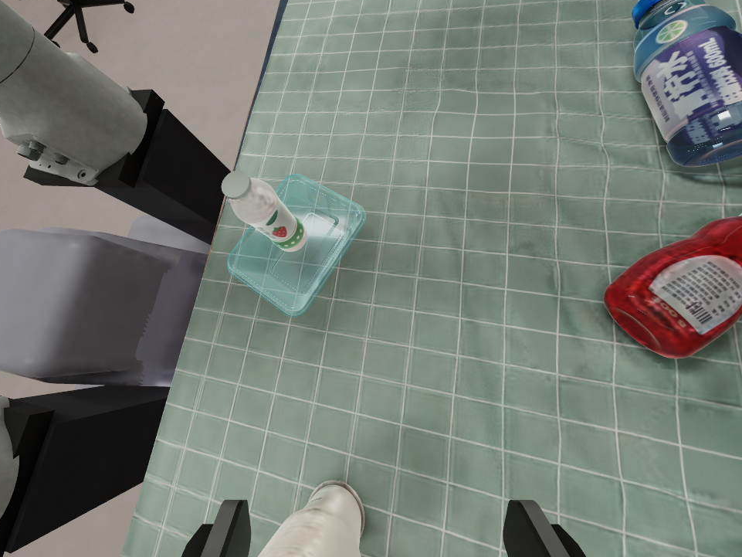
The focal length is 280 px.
Tool tip moves 320 millimeters along its heading. Still short of the small white bottle at pixel 270,219 afterwards? Return a boolean. False
What's the along-axis gap between the gripper tips and the red ketchup bottle at pixel 700,300 (mm)? 144 millimeters.
how far left right up down to get on the red ketchup bottle at pixel 700,300
Answer in mm. Right 284 millimeters, up 14 millimeters.
